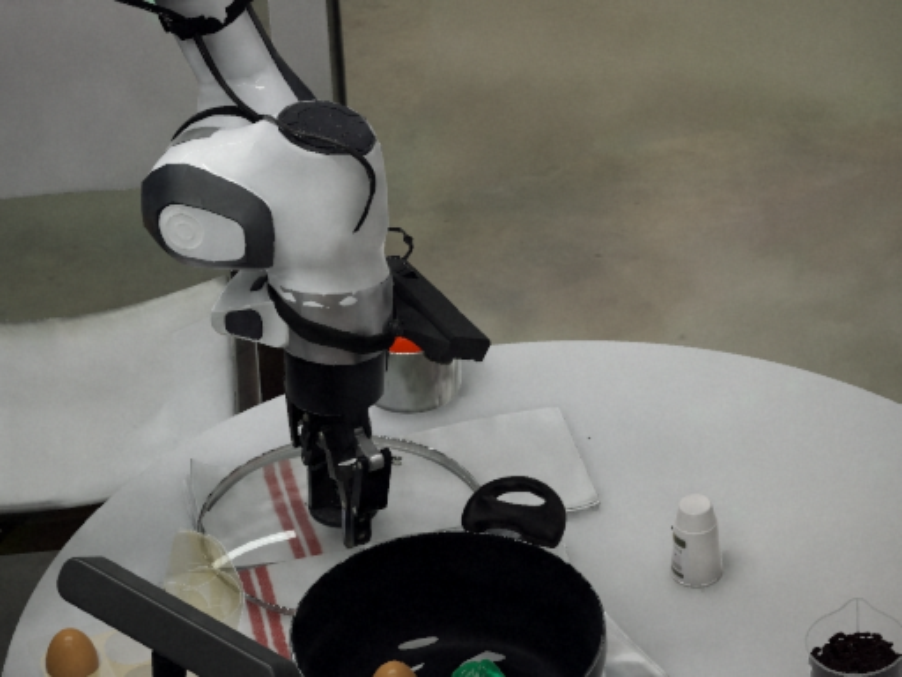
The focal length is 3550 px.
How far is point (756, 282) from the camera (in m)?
4.544
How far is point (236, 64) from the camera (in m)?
2.605
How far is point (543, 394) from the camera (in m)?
3.137
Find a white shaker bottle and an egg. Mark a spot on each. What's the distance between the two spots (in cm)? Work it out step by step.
White shaker bottle: at (691, 531), depth ≈ 287.4 cm
Egg: at (81, 654), depth ≈ 278.8 cm
Difference in the image plane ≈ 49.3 cm
Depth difference = 287.4 - 278.8 = 8.6 cm
Total distance = √(difference in the image plane² + depth difference²) = √(49.3² + 8.6²) = 50.0 cm
